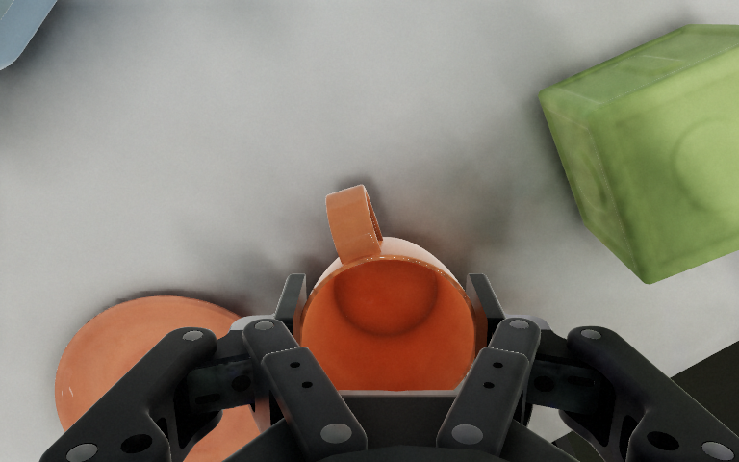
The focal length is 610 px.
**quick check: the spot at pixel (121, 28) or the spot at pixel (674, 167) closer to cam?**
the spot at pixel (674, 167)

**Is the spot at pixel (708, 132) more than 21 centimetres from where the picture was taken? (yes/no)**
no

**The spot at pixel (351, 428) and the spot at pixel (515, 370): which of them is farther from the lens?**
the spot at pixel (515, 370)

